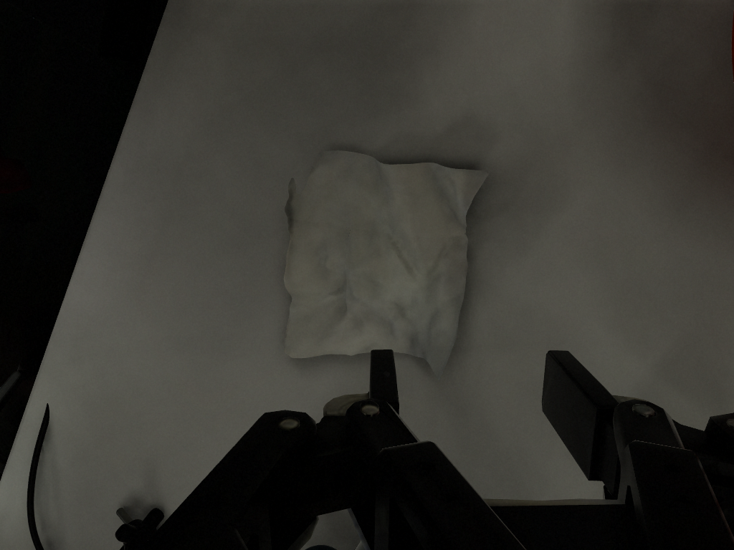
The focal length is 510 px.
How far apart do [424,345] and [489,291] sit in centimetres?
4.3

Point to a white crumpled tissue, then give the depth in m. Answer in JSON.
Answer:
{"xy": [381, 274], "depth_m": 0.267}

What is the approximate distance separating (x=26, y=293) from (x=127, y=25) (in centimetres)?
116.9

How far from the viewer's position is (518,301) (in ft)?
0.813

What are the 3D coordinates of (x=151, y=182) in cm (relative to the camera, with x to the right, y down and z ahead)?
(-14.0, -6.0, 33.2)

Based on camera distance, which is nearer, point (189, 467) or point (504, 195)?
point (504, 195)

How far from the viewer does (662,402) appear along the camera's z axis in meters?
0.230

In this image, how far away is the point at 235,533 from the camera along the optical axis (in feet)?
0.267

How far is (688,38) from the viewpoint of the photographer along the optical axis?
0.201 metres

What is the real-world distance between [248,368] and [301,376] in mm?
40

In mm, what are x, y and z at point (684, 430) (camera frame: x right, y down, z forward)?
(75, 37, 121)

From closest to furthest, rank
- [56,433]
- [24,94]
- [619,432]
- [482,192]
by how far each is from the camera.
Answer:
[619,432], [482,192], [56,433], [24,94]

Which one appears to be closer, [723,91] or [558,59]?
[723,91]

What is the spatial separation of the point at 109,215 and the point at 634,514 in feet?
1.170

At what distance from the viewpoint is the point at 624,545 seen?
82 millimetres

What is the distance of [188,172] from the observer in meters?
0.318

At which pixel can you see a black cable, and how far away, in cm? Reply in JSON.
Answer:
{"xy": [34, 533], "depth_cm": 44.6}

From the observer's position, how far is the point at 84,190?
4.863ft

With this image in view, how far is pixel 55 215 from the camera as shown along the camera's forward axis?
155.5 centimetres
